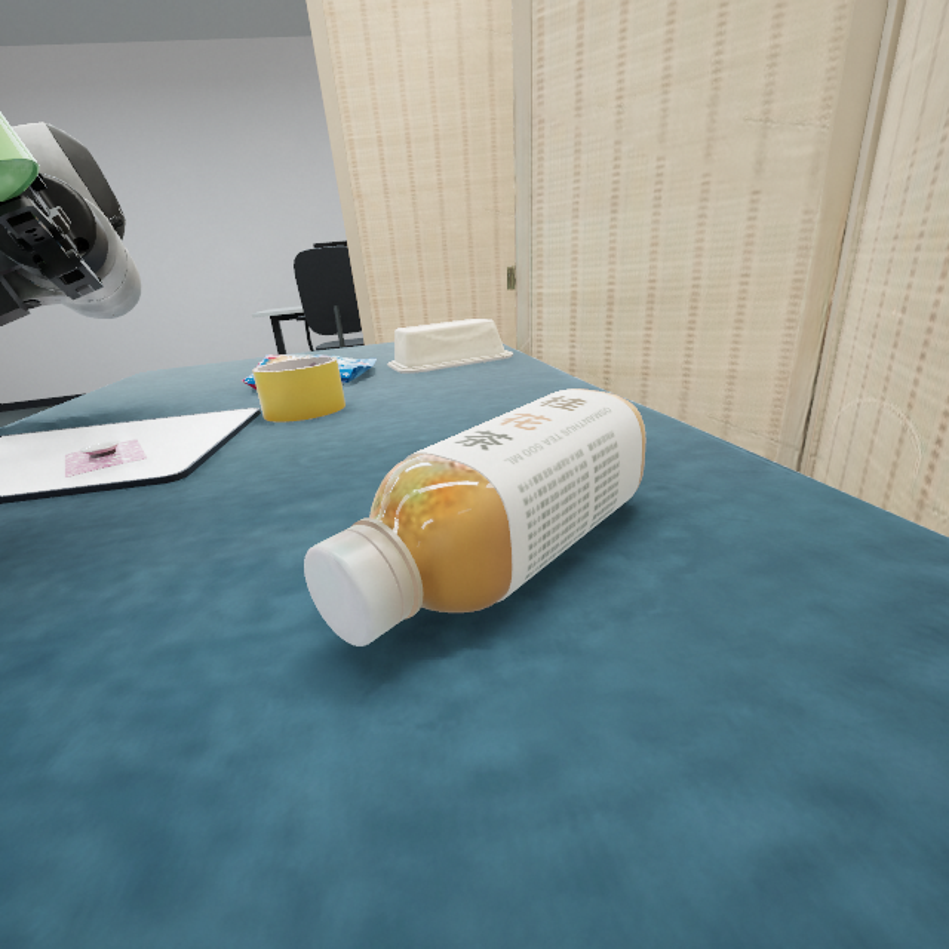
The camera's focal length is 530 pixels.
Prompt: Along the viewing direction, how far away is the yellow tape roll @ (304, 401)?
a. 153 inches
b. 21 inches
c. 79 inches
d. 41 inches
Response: b

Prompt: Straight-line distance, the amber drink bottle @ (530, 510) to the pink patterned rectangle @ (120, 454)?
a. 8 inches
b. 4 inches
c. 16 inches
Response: c

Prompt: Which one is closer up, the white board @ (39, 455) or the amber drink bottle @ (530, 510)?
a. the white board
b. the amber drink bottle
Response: b

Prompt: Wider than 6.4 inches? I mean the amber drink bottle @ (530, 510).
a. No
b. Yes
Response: a

